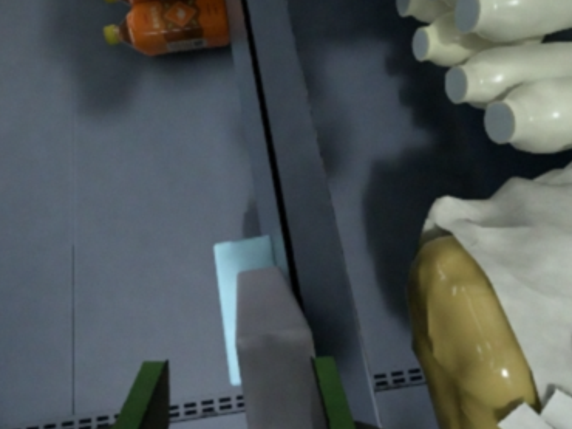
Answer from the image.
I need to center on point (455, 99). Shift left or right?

Looks like right.

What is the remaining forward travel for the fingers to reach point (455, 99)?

27.7 cm or so.

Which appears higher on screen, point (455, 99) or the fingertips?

Point (455, 99) is higher in the image.

